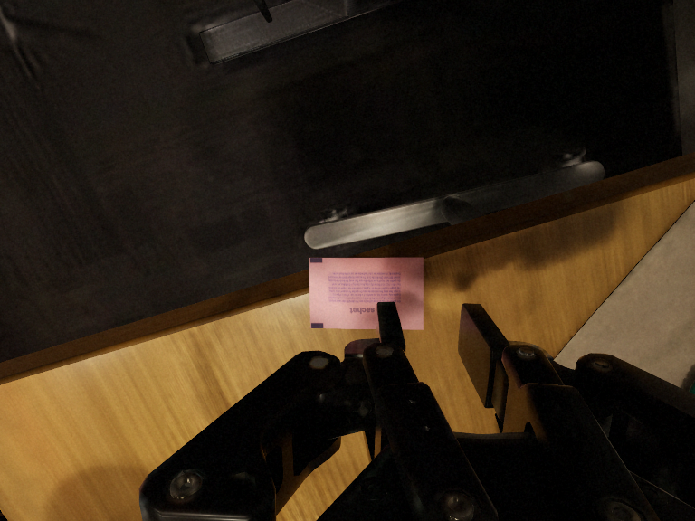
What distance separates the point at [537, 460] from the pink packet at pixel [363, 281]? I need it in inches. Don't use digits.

Five inches.

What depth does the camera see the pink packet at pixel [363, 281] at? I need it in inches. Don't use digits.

Eight inches.

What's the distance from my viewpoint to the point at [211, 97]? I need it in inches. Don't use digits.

Thirty-six inches.

